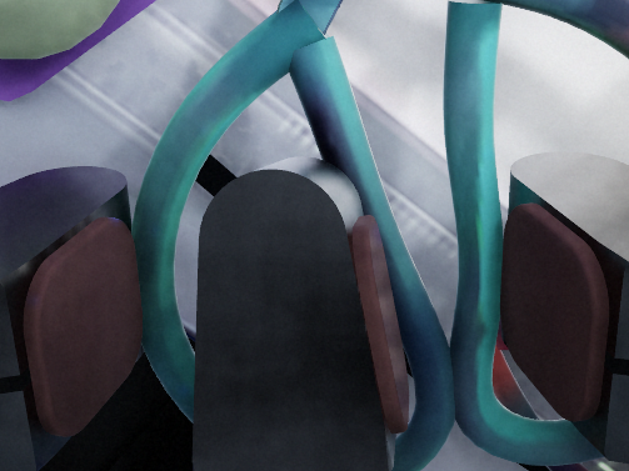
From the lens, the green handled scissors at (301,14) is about 6.0 in away.
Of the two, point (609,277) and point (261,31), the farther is point (261,31).
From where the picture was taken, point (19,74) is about 7.6 in away.
